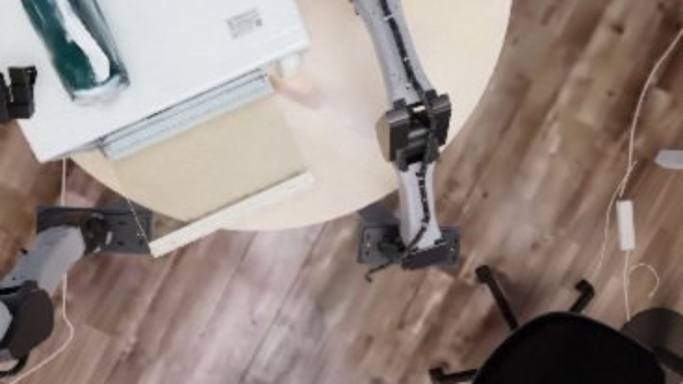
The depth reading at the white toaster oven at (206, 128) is 1.008 m.
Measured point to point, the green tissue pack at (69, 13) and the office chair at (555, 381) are 1.486 m apart.
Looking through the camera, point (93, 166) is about 1.024 m away.
